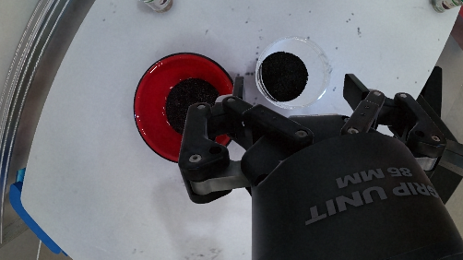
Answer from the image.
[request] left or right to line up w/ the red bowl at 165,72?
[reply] left
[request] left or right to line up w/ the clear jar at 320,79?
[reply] right
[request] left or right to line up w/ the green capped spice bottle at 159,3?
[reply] left
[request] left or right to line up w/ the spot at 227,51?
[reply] left
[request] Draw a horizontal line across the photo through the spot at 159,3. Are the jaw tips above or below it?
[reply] below
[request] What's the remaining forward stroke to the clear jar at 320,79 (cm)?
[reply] 2.2 cm
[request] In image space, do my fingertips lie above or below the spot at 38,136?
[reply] above
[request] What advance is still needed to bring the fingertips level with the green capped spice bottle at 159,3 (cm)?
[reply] 17.2 cm
